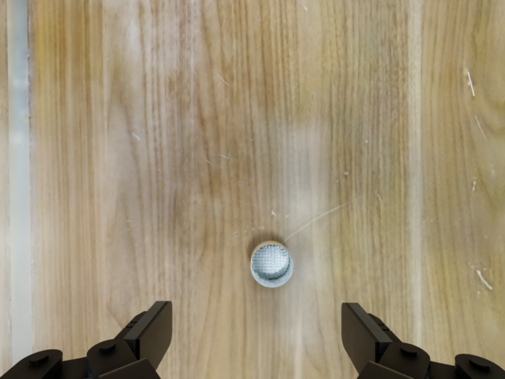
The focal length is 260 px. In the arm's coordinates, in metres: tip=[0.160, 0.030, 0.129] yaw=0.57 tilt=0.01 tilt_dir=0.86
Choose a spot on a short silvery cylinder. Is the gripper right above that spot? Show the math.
Short silvery cylinder: pixel (262, 261)
Going straight down, the gripper lands at: (255, 264)
Offset right in the picture ≈ 0.007 m
Offset up in the picture ≈ 0.002 m
Picture right, in the arm's axes = (cos(yaw), sin(yaw)) = (cos(0.57), sin(0.57)) = (0.842, 0.540)
Picture up, in the arm's axes = (-sin(yaw), cos(yaw)) = (-0.540, 0.842)
Move = offset right × picture right + offset up × picture up = 0.007 × (0.842, 0.540) + 0.002 × (-0.540, 0.842) = (0.005, 0.005) m
New position = tip + move = (0.160, 0.030) + (0.005, 0.005) = (0.165, 0.035) m
Length of the move = √(0.005² + 0.005²) = 0.007 m
Lined up (within 0.02 m)? 0.007 < 0.02, so yes
